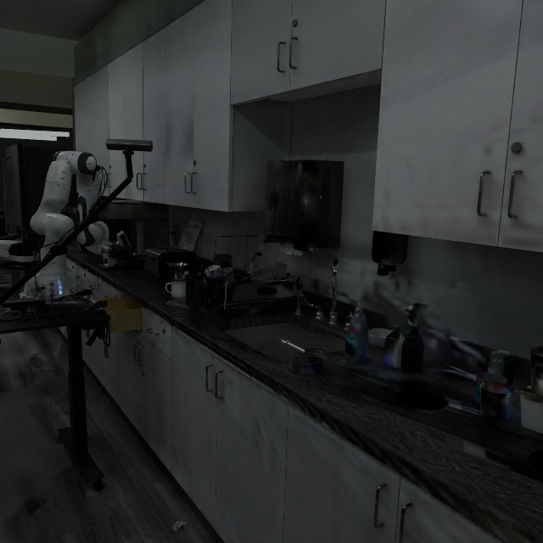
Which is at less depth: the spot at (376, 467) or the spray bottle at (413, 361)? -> spot at (376, 467)
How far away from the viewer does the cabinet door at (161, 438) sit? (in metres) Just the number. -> 2.54
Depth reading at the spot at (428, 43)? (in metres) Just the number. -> 1.39
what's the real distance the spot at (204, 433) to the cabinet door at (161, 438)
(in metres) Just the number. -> 0.53
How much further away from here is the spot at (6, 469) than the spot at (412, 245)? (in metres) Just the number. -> 0.73
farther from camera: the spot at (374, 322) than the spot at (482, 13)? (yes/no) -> yes
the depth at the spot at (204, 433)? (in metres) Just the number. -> 2.10
